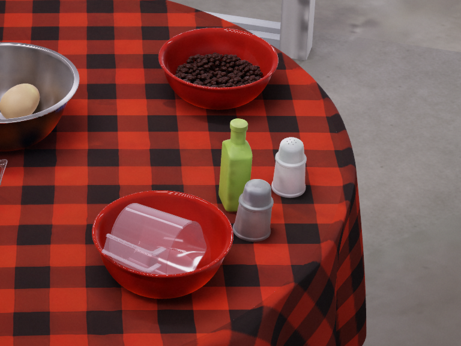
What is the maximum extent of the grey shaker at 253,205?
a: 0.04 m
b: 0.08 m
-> b
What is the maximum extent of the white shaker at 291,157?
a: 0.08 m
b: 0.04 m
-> a
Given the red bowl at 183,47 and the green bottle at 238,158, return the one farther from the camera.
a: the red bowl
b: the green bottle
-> a
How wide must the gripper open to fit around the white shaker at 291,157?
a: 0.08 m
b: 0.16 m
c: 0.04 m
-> c
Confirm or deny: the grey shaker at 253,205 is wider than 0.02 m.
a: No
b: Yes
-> b
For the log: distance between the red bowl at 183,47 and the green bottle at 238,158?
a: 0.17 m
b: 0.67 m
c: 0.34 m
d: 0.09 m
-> c
